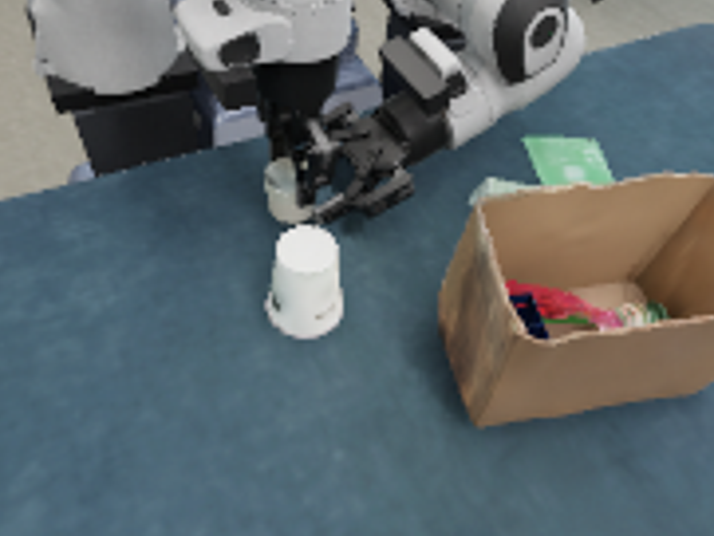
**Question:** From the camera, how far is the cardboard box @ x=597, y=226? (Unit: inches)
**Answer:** 20.6

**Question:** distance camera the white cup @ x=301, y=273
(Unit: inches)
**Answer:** 19.5

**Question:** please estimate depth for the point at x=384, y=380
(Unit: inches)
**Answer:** 21.0

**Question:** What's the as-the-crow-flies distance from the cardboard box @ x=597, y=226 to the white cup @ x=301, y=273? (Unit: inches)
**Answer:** 10.4

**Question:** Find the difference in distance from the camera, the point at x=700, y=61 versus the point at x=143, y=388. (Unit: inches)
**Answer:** 16.1

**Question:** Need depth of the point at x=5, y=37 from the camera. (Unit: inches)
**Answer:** 80.4

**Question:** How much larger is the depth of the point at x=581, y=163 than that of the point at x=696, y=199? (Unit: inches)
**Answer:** 7.9

